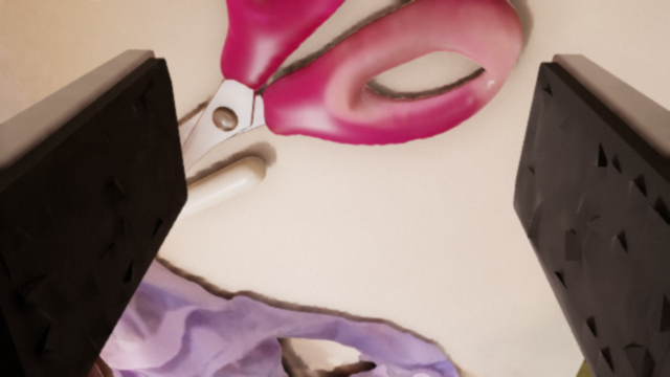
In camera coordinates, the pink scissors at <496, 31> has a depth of 13.5 centimetres.
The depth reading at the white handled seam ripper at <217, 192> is 19.1 centimetres.
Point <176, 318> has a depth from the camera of 25.9 centimetres.
